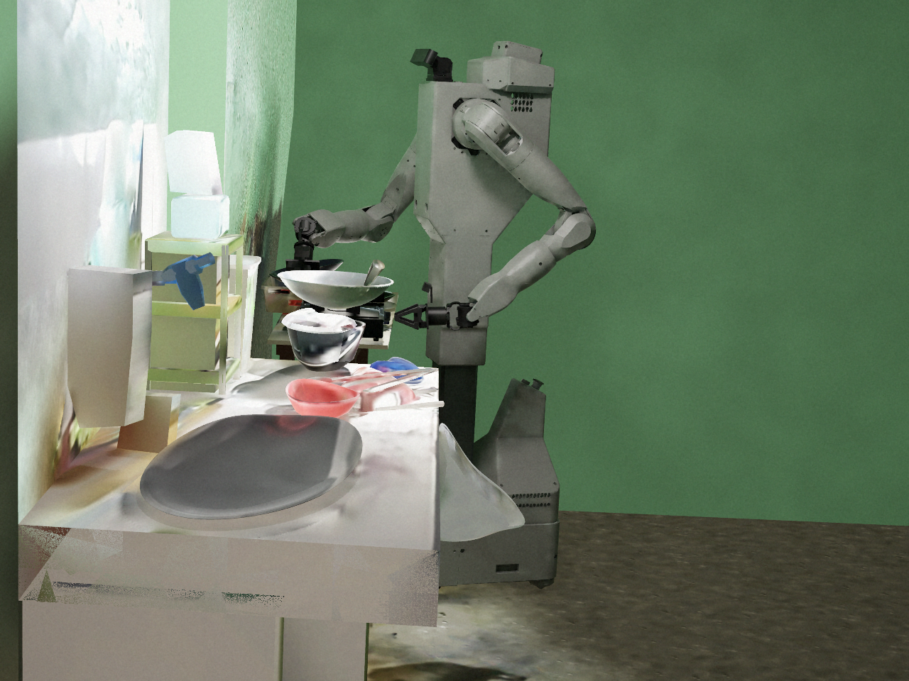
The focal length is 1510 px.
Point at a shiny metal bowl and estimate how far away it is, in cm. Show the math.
Location: (327, 347)
Edges: (293, 350), (359, 343)
Apparent size = sqrt((359 - 293)^2 + (350 - 343)^2) = 66 px
Physical size ≈ 16.8 cm
Depth = focal length * physical size / apparent size = 1510 * 16.8 / 66 = 384.4 cm
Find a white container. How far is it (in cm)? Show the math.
Location: (196, 176)
Edges: (193, 130), (201, 239)
Apparent size = sqrt((201 - 193)^2 + (239 - 130)^2) = 109 px
Physical size ≈ 24.7 cm
Depth = focal length * physical size / apparent size = 1510 * 24.7 / 109 = 342.2 cm
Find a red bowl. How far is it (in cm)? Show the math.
Location: (315, 394)
Edges: (287, 395), (356, 401)
Apparent size = sqrt((356 - 287)^2 + (401 - 395)^2) = 69 px
Physical size ≈ 14.9 cm
Depth = focal length * physical size / apparent size = 1510 * 14.9 / 69 = 326.1 cm
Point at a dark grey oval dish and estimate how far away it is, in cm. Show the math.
Location: (306, 455)
Edges: (141, 477), (361, 453)
Apparent size = sqrt((361 - 141)^2 + (477 - 453)^2) = 221 px
Physical size ≈ 42.5 cm
Depth = focal length * physical size / apparent size = 1510 * 42.5 / 221 = 290.4 cm
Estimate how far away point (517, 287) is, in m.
4.573
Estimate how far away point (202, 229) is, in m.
3.457
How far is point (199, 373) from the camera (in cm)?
348.0
